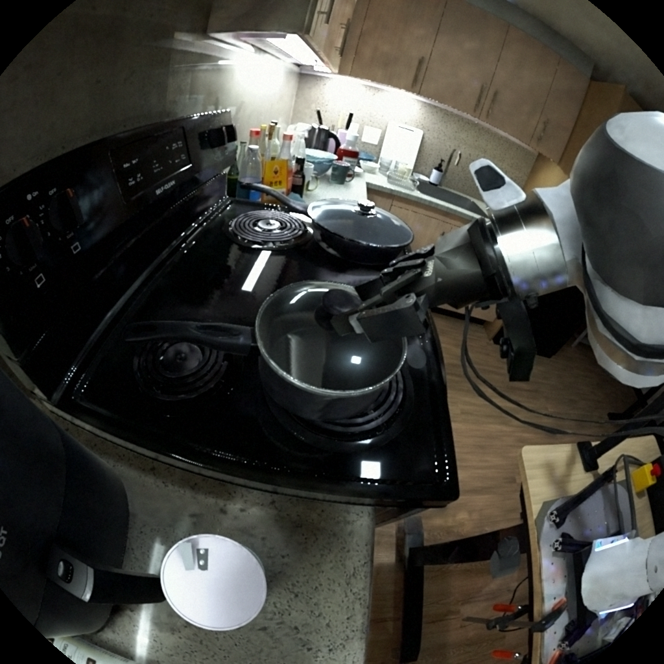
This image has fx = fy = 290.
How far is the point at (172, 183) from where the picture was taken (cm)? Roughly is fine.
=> Looks like 45 cm.
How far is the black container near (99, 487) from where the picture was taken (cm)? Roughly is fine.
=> Looks like 20 cm.
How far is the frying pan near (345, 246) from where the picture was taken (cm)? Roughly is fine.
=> Looks like 60 cm.
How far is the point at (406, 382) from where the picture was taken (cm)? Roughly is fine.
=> Looks like 44 cm.
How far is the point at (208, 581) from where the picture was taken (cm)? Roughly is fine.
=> Looks like 15 cm.
